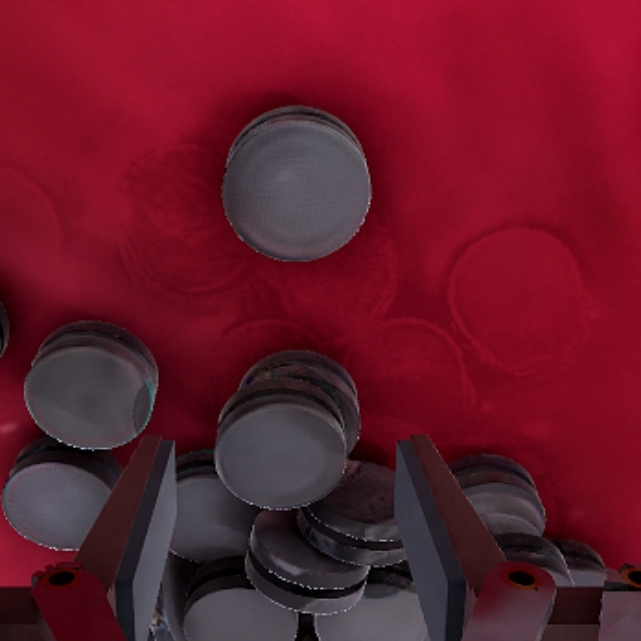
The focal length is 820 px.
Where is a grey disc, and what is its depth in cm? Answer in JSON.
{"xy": [279, 463], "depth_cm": 20.6}
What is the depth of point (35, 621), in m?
0.123
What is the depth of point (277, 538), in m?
0.217
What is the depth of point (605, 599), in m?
0.121
